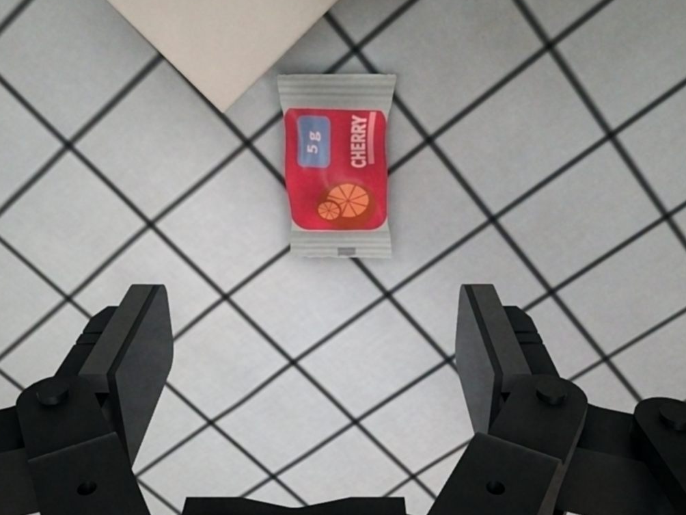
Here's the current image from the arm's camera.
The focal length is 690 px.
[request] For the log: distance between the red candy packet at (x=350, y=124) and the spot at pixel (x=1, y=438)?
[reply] Approx. 0.145 m.
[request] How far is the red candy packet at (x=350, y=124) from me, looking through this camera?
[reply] Approx. 0.225 m.
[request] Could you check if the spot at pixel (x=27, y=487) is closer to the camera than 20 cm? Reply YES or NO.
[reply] YES.
